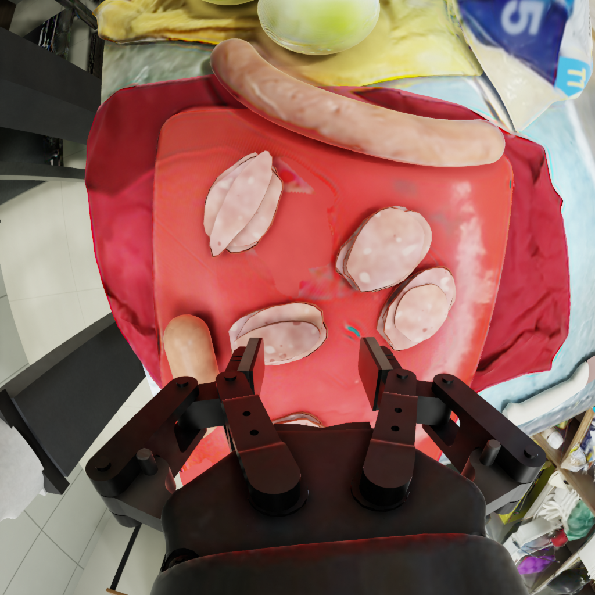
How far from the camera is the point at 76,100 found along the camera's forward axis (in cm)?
46.4

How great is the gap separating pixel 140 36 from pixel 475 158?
0.850 feet

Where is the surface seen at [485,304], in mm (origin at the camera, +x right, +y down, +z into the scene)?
(146, 6, 202)

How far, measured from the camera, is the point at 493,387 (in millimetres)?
239

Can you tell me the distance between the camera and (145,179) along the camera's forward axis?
18.4cm

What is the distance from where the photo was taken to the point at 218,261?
193 millimetres

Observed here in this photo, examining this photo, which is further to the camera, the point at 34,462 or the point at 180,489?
the point at 34,462

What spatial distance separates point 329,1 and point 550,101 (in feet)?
0.634

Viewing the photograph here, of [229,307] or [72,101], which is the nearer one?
[229,307]

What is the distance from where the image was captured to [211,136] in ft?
0.557

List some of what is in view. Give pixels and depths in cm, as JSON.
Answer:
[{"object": "whole pink sausage", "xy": [322, 117], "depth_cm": 14.1}, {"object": "sausage slice", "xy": [383, 264], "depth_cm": 18.1}]

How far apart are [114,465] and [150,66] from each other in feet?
0.826

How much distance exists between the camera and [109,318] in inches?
23.77

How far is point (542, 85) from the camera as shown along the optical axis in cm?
13.5

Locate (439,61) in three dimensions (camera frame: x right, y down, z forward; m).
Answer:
(0.106, -0.177, 0.158)

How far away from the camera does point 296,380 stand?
21.7cm

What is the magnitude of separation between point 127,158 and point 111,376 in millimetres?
452

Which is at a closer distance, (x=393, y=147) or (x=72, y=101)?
(x=393, y=147)
